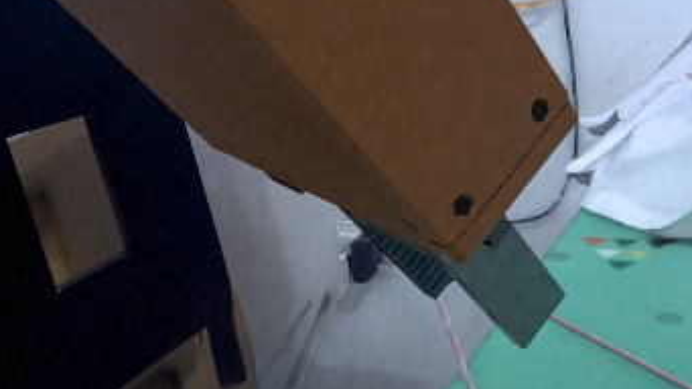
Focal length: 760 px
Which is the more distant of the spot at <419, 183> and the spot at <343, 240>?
spot at <343, 240>
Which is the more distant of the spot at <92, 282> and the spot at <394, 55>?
spot at <92, 282>
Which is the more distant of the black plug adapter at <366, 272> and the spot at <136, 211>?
black plug adapter at <366, 272>
